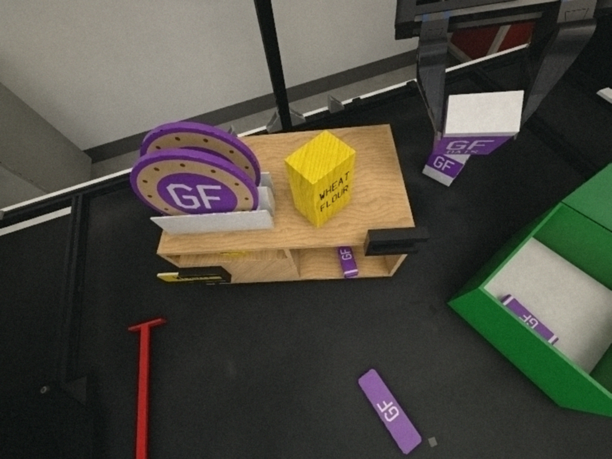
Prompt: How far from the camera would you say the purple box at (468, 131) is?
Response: Its depth is about 20.7 centimetres.

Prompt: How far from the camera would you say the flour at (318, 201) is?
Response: Its depth is about 23.1 centimetres.

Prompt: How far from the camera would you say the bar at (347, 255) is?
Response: Its depth is about 37.0 centimetres.

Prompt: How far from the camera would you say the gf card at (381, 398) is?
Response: Its depth is about 30.0 centimetres.

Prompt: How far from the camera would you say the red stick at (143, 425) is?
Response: Its depth is about 30.0 centimetres.

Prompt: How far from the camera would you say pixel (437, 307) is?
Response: Its depth is about 34.4 centimetres.

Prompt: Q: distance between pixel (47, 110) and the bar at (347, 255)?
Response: Roughly 179.9 centimetres.

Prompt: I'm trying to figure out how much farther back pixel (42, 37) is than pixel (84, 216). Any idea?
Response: Approximately 61.1 centimetres.

